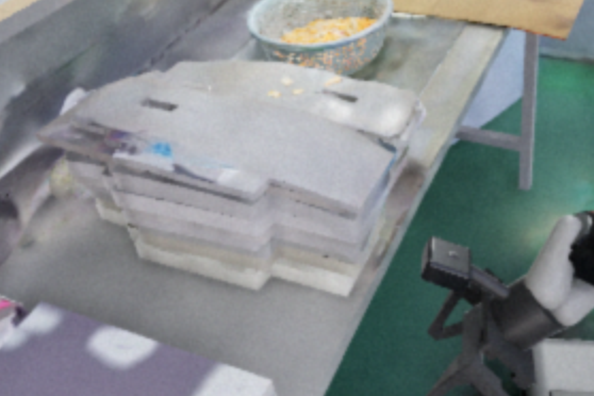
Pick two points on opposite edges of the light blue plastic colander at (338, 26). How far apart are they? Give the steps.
True size ≈ 25.9 cm
Edges: (253, 8), (385, 36)
Size in the image = √((385 - 253)² + (36 - 8)²) = 135 px
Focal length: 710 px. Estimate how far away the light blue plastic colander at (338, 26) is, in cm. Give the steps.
Depth = focal length · true size / size in the image = 710 · 25.9 / 135 = 136.2 cm
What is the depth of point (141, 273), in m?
0.977
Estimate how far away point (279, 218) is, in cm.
84.2
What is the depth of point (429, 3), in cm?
147.7
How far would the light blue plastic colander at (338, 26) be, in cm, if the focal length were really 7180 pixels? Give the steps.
Depth = focal length · true size / size in the image = 7180 · 25.9 / 135 = 1377.5 cm
